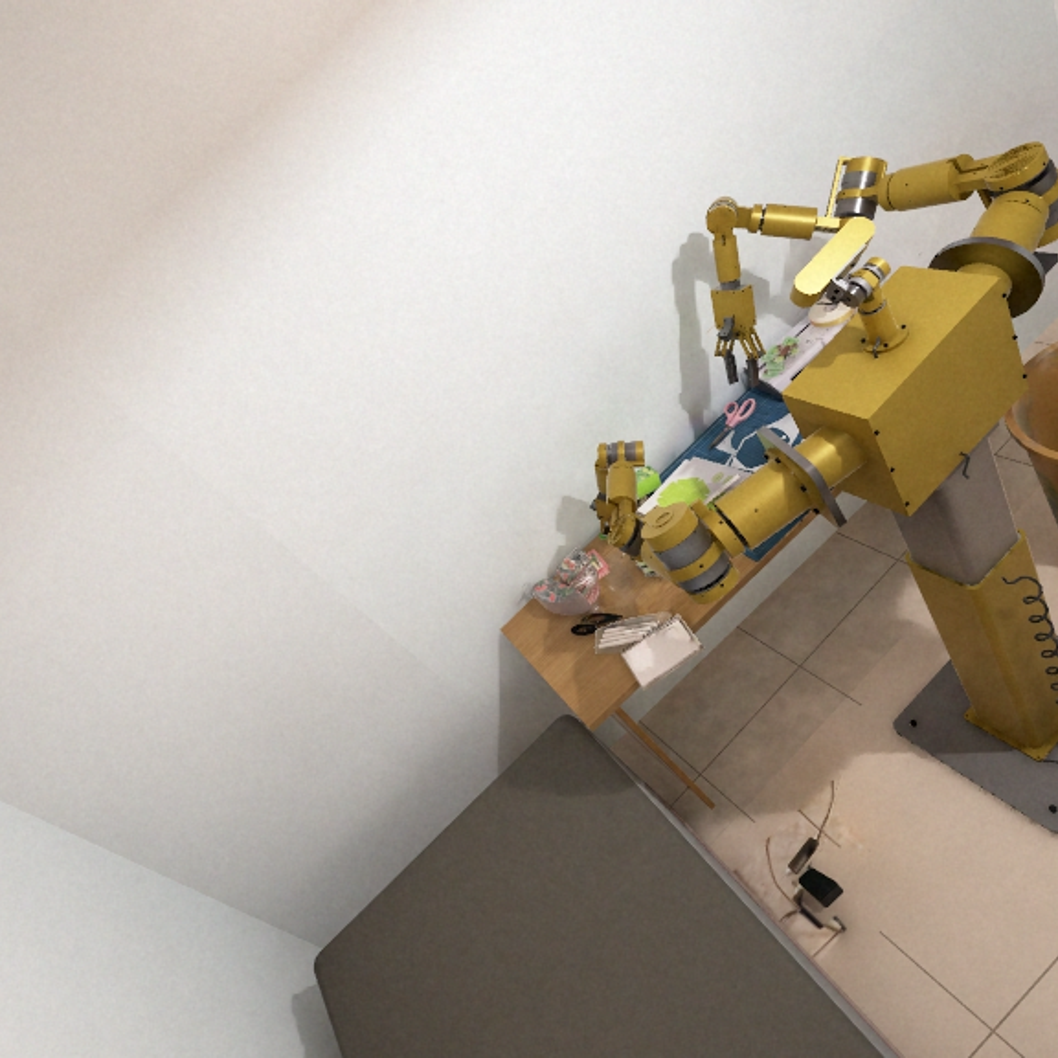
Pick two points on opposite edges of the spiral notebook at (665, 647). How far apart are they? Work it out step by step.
Actual size ~ 16.5 cm
Opposite edges: (632, 670), (690, 631)
Size in pixels = sqrt((690 - 632)**2 + (670 - 631)**2) = 70 px
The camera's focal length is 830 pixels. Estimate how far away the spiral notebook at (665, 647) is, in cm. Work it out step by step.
Distance = focal length * actual size / size in pixels = 830 * 16.5 / 70 = 195.6 cm
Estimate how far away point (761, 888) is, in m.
2.217
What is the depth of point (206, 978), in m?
2.026
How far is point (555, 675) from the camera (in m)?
2.117
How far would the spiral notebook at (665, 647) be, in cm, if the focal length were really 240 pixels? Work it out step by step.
Distance = focal length * actual size / size in pixels = 240 * 16.5 / 70 = 56.6 cm
